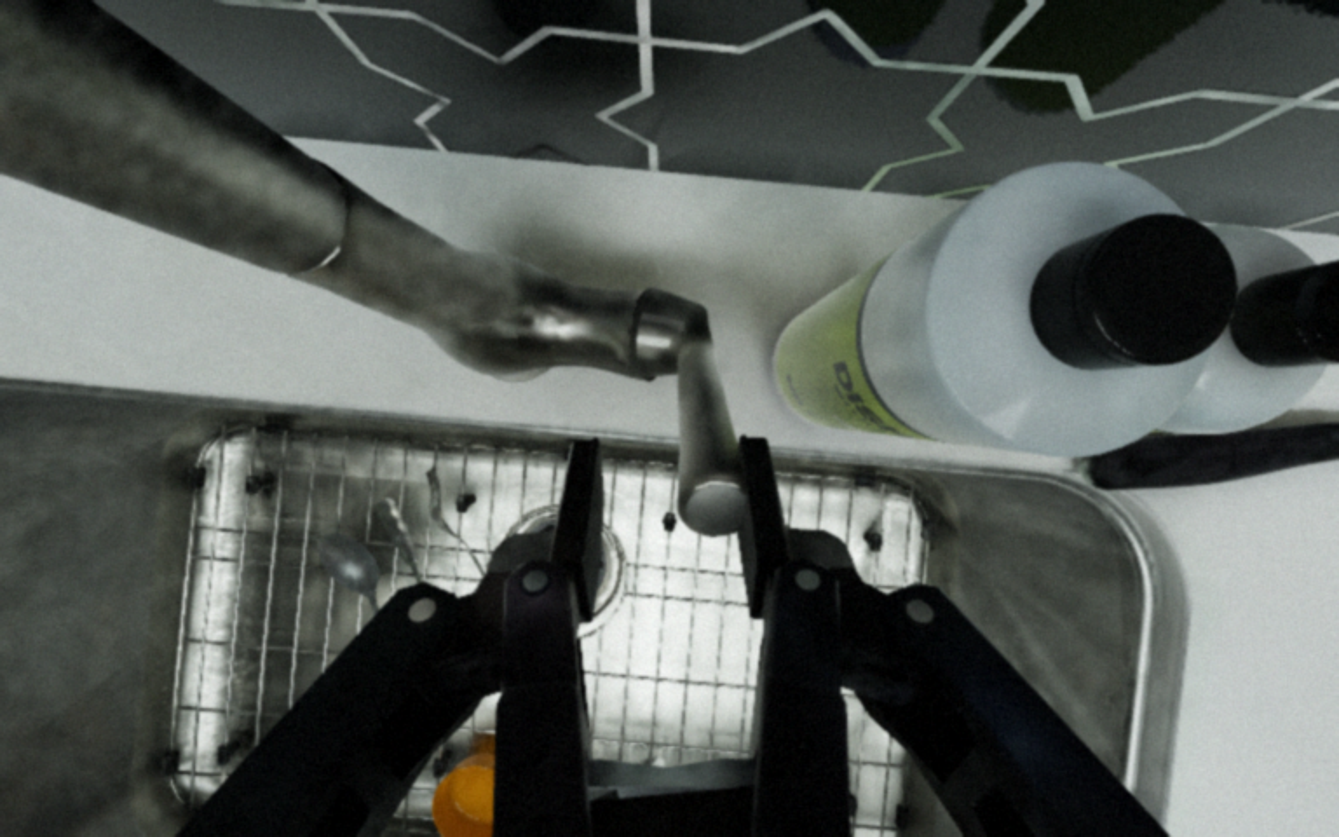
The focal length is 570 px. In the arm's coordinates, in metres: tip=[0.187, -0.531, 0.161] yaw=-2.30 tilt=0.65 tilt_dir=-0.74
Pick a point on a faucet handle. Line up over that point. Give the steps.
Faucet handle: pixel (687, 337)
Going straight down, the gripper lands at: (668, 434)
Gap right in the picture: about 0.006 m
Gap up in the picture: about 0.039 m
Picture right, in the arm's axes = (cos(yaw), sin(yaw)) = (cos(-2.30), sin(-2.30)) = (-0.666, -0.746)
Picture up, in the arm's axes = (-sin(yaw), cos(yaw)) = (0.746, -0.666)
Move = gap right * picture right + gap up * picture up = 0.006 * (-0.666, -0.746) + 0.039 * (0.746, -0.666) = (0.025, -0.030) m
Target = tip + move = (0.187, -0.531) + (0.025, -0.030) = (0.212, -0.561) m
Distance to move = sqrt(0.025^2 + (-0.030)^2) = 0.039 m
Lined up already (within 0.02 m)? 0.039 >= 0.02, so no
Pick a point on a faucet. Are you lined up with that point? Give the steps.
Faucet: pixel (490, 319)
Going straight down, the gripper lands at: (668, 434)
Gap right in the picture: about -0.064 m
Gap up in the picture: about 0.045 m
Picture right, in the arm's axes = (cos(yaw), sin(yaw)) = (cos(-2.30), sin(-2.30)) = (-0.666, -0.746)
Picture up, in the arm's axes = (-sin(yaw), cos(yaw)) = (0.746, -0.666)
Move = gap right * picture right + gap up * picture up = -0.064 * (-0.666, -0.746) + 0.045 * (0.746, -0.666) = (0.076, 0.018) m
Target = tip + move = (0.187, -0.531) + (0.076, 0.018) = (0.263, -0.513) m
Distance to move = sqrt(0.076^2 + 0.018^2) = 0.078 m
Lined up (within 0.02 m)? 0.078 >= 0.02, so no
